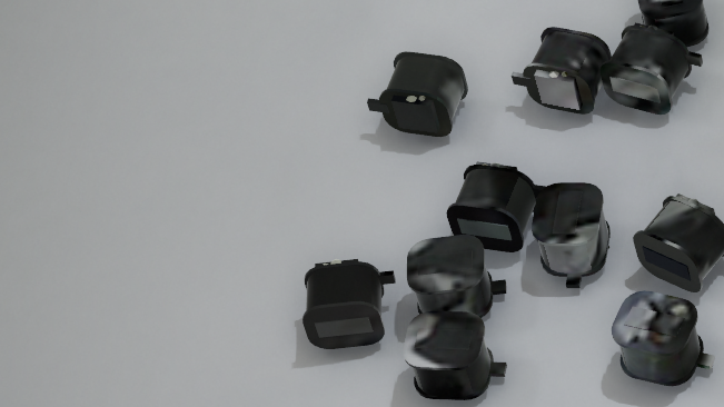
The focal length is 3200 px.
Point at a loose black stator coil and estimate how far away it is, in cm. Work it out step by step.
Position in the image: (657, 77)
Endpoints: (622, 104), (673, 32)
Size in the image = sqrt((673 - 622)^2 + (104 - 32)^2) = 88 px
True size ≈ 3.5 cm
Depth = focal length * true size / size in the image = 3200 * 3.5 / 88 = 127.3 cm
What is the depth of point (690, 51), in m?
1.217
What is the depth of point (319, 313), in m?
1.162
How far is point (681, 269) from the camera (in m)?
1.159
